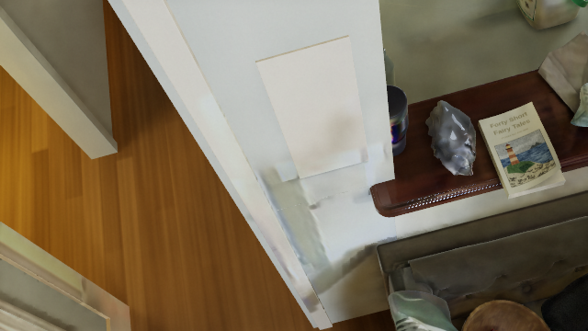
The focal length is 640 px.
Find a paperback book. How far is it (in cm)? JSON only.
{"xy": [514, 154], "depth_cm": 143.8}
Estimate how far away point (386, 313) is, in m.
2.431
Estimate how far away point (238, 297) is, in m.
2.563
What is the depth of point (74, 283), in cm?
219.3
